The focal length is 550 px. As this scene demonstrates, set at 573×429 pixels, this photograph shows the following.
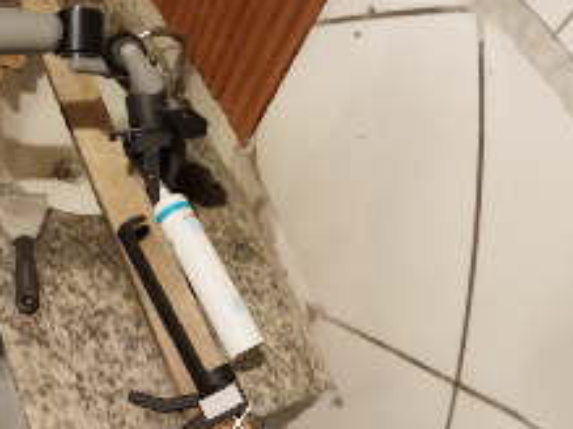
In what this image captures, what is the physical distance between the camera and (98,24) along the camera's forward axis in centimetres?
61.7

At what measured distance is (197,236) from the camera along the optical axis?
2.259 feet

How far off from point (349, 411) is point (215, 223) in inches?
13.60

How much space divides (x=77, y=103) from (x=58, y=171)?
19.4cm

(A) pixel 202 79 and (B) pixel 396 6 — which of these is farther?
(A) pixel 202 79

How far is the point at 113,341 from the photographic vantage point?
0.67m

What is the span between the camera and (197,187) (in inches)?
34.47

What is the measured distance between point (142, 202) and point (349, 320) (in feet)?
1.11

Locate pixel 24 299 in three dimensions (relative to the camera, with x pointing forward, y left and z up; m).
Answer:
(0.641, 0.331, -0.103)

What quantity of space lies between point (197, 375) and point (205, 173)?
0.37 meters

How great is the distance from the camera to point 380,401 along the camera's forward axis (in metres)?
0.70

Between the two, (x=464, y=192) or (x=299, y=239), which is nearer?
(x=464, y=192)

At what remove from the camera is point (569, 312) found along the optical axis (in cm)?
47.4

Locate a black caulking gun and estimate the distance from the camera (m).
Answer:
(215, 385), 0.624 m

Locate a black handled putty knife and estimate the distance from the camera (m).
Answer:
(19, 221), 0.704 m

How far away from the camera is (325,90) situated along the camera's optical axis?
697mm

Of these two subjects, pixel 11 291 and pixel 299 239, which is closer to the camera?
pixel 11 291

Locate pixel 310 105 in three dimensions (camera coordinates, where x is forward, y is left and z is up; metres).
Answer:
(0.726, -0.034, 0.143)

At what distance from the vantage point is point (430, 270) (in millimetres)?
610
